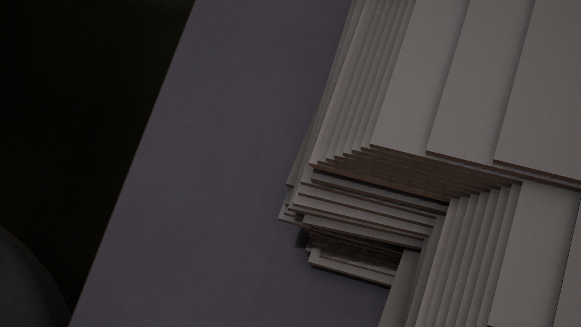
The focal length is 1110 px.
**Question:** What's the z-distance of the stacked blanks located at (367, 266) from the camera (m)?
**Answer:** 0.298 metres.

**Question:** Please give distance of the stacked blanks located at (367, 266) from the spot at (513, 1). Answer in m.
**Answer:** 0.087 metres.

**Question:** What's the range from the camera to the spot at (513, 1) (m)?
**Answer:** 0.248 metres.

